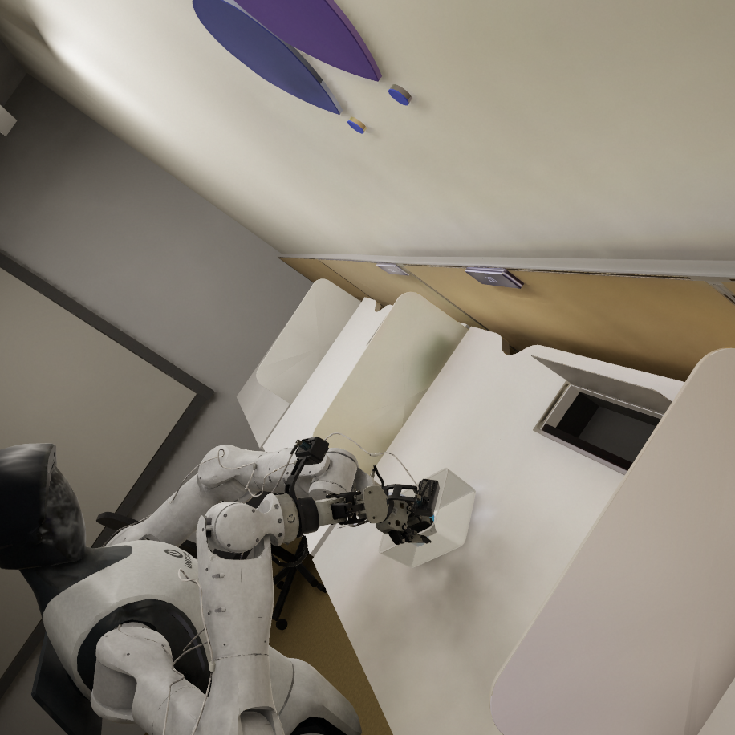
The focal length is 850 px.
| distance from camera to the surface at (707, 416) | 104 centimetres |
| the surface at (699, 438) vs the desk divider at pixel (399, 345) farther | the desk divider at pixel (399, 345) |
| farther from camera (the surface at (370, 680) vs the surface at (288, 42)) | the surface at (370, 680) |
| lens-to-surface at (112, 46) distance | 234 centimetres |
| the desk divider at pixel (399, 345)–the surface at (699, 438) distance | 141 centimetres |
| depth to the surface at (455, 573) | 170 centimetres |
